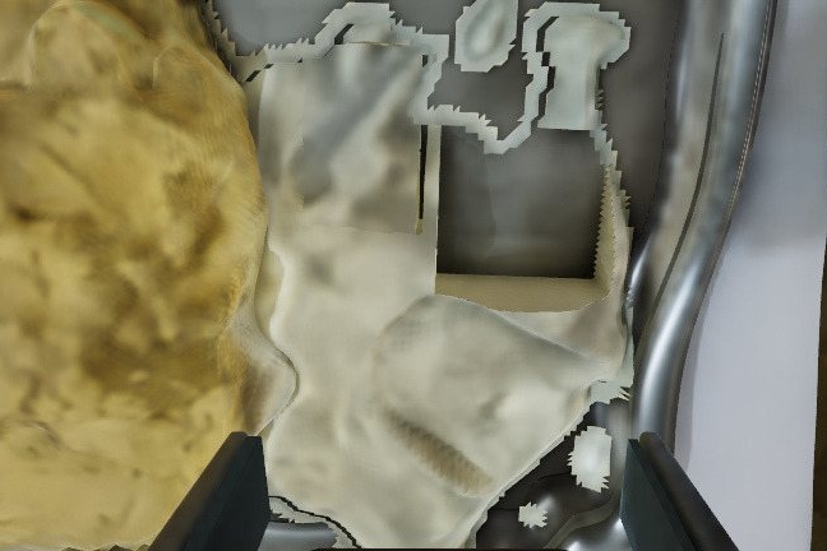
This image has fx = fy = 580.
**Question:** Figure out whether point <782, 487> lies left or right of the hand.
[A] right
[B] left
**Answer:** [A]

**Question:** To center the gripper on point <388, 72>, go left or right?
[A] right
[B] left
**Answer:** [B]

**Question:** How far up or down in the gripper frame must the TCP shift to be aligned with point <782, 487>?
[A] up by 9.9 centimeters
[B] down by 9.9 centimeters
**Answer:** [B]

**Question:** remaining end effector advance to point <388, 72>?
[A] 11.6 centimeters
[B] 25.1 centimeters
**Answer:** [A]

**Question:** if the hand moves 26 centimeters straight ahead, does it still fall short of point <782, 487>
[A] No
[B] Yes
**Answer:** [A]

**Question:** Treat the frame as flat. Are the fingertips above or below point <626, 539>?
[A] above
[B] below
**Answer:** [A]

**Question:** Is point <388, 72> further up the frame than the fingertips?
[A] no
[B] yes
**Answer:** [B]

